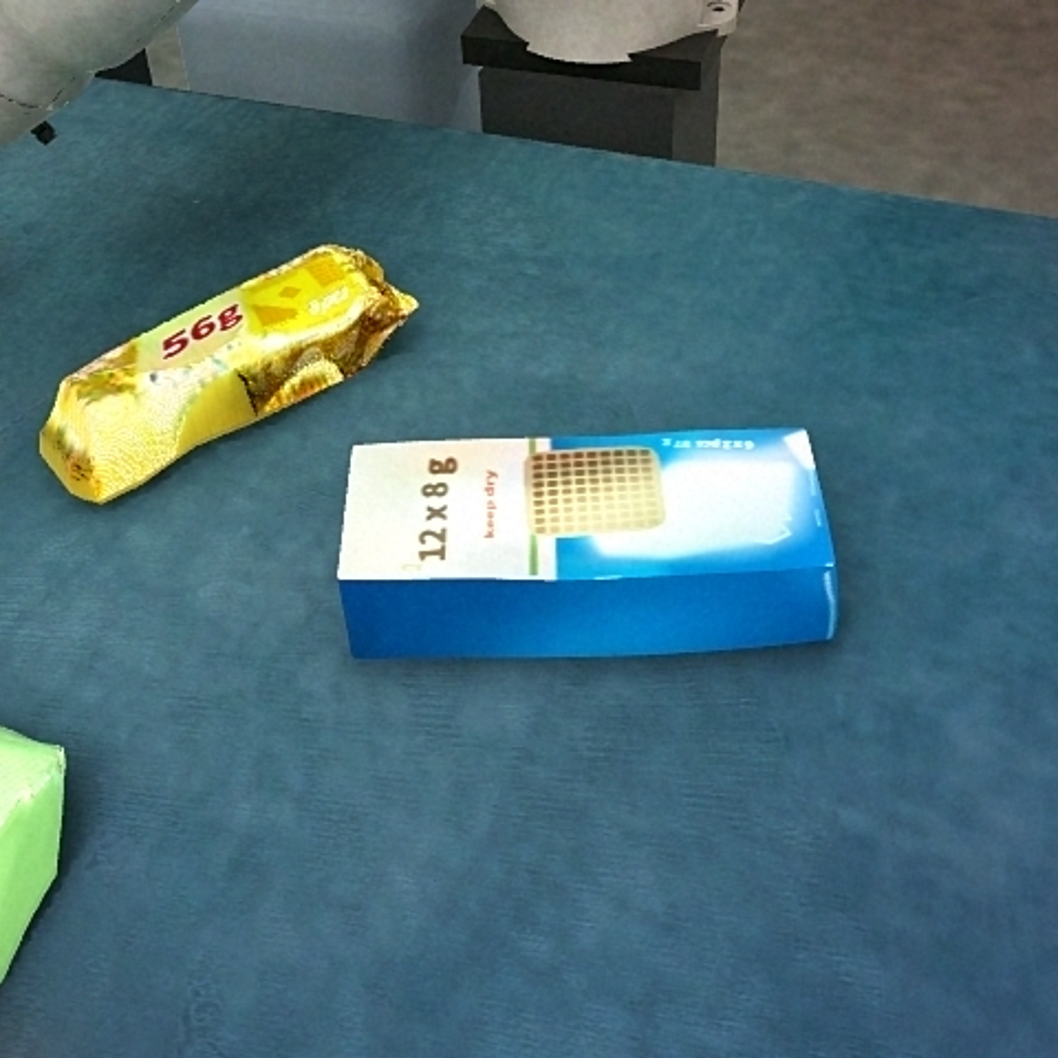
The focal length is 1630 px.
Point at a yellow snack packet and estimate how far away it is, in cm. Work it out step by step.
Position in the image: (254, 369)
Opposite edges: (46, 458), (387, 282)
Apparent size = √((387 - 46)² + (458 - 282)²) = 384 px
Actual size ≈ 20.5 cm
Distance from the camera = focal length · actual size / apparent size = 1630 · 20.5 / 384 = 87.0 cm
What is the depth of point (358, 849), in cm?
66.9
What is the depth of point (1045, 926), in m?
0.62
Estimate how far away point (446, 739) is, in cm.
70.8
